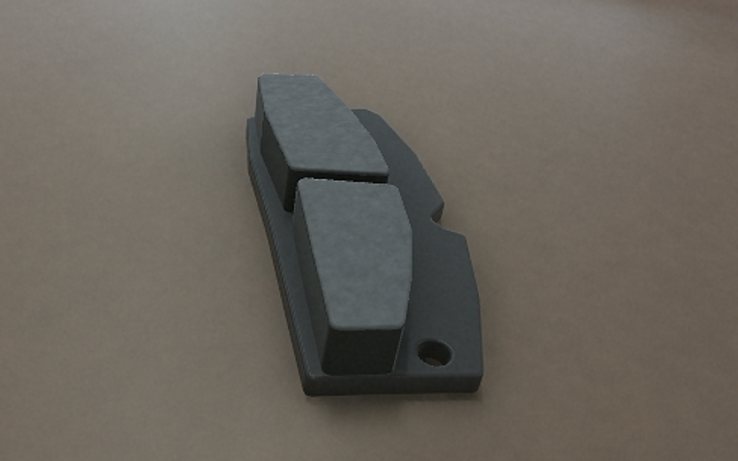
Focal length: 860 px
### What distance is there between the dark grey curved block at (x=335, y=241) and the point at (x=626, y=244)? Give it in centimetres.
7.7 centimetres

### Which is nearer in depth, the point at (x=247, y=372) or the point at (x=626, y=244)?
the point at (x=247, y=372)

### I want to know how far the point at (x=303, y=385) is from the point at (x=247, y=372). Give it in centimetres.
1.0 centimetres

